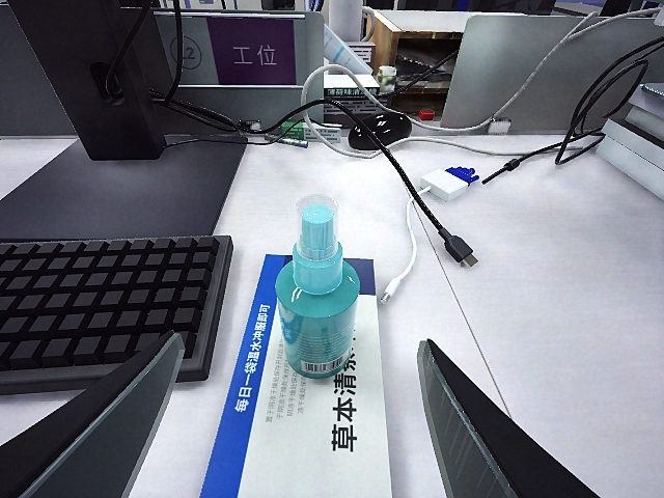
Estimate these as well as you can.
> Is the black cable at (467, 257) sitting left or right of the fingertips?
Right.
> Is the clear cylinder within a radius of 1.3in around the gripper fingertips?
No.
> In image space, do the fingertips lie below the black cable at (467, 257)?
Yes.
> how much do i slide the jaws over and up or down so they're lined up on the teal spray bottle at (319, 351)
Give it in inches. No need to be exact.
0in right, 2in down.
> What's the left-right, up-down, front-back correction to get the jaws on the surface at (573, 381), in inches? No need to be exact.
7in right, 5in down, 3in forward.
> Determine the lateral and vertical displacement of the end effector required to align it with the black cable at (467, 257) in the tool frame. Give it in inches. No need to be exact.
6in right, 3in down.
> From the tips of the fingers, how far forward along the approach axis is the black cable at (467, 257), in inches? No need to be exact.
8in.
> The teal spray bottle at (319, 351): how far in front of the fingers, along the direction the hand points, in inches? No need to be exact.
2in.
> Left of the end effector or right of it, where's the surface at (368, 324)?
Right.
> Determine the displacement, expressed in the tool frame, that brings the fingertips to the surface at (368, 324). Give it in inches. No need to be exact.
1in right, 3in down, 4in forward.
